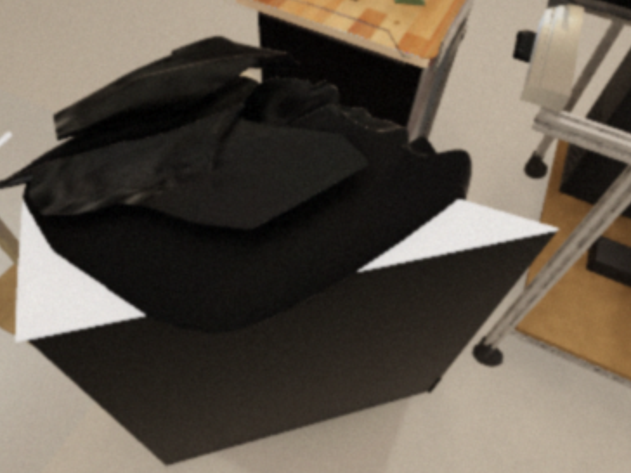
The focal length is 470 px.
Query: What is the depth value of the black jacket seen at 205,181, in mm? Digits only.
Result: 378
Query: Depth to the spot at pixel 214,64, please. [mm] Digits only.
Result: 432
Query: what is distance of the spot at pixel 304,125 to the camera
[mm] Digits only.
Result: 425
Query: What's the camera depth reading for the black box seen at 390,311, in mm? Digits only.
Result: 490
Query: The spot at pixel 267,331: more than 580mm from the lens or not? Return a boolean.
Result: False
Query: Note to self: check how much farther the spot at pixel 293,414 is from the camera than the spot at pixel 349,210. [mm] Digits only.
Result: 335
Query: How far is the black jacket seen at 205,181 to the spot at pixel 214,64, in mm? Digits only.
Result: 126
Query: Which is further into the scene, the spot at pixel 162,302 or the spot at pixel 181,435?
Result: spot at pixel 181,435
